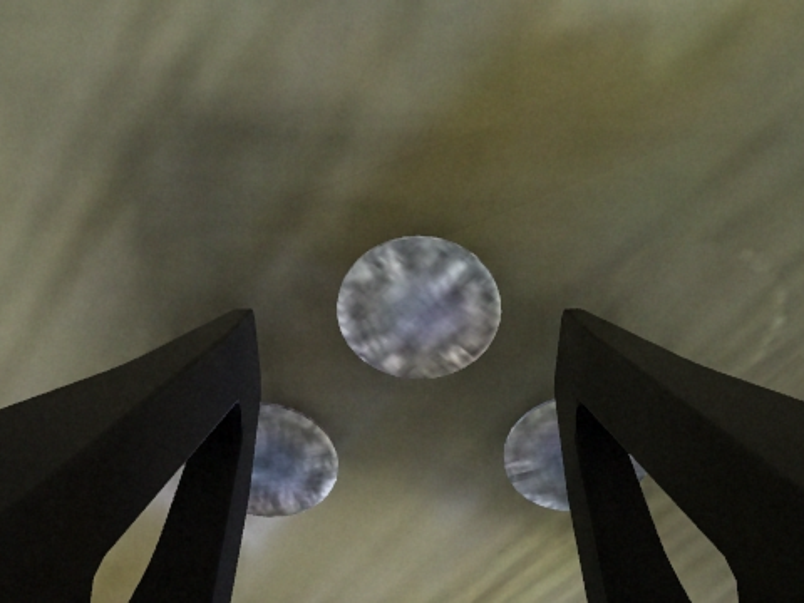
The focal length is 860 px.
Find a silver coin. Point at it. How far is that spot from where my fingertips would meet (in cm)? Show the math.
Where the fingertips would meet: at (407, 347), depth ≈ 12.3 cm
Silver coin: at (407, 322), depth ≈ 13.2 cm
Ahead = object depth - fingertip depth = 13.2 - 12.3 = 0.9 cm
Right of the fingertips ≈ 0.0 cm
Down from the fingertips ≈ -0.3 cm
Total distance = √(ahead² + right² + down²) = √(0.9² + 0.0² + (-0.3)²) = 0.9 cm
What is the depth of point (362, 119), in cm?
11.8
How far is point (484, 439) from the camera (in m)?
0.147
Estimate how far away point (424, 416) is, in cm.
14.5
